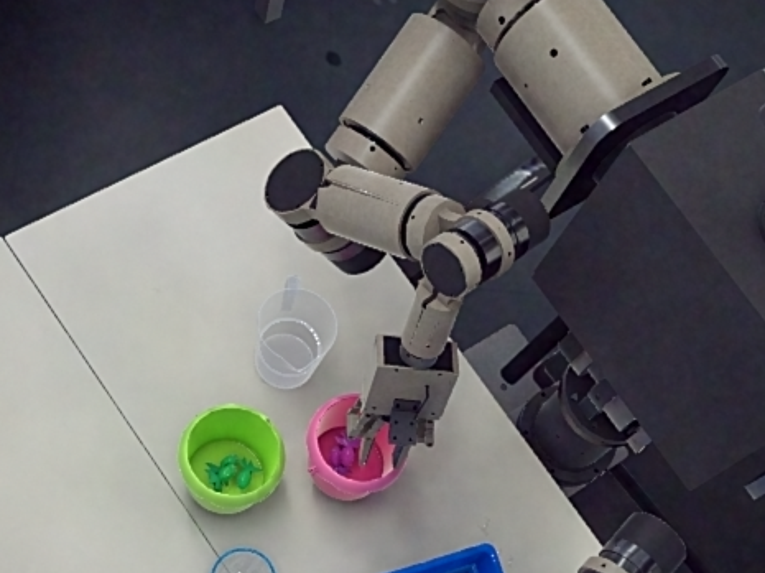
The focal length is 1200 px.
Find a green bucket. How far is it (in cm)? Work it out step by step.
Position in the image: (249, 425)
Opposite edges: (184, 480), (279, 432)
Span in the image = √((279 − 184)² + (480 − 432)²) = 106 px
Actual span ≈ 11.7 cm
Depth = focal length × actual span / span in the image = 1200 × 11.7 / 106 = 132.5 cm
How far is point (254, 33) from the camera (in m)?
2.527
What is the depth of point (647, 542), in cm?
98.3
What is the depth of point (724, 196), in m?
1.057
